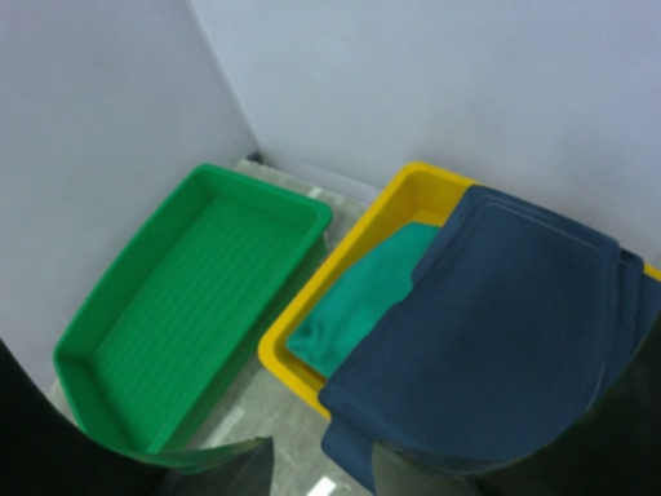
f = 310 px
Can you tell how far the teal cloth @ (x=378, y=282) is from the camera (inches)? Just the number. 9.8
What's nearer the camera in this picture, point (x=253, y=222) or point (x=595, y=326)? point (x=595, y=326)
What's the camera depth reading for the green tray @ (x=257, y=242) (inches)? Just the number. 15.4
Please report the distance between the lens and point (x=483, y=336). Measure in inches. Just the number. 7.9
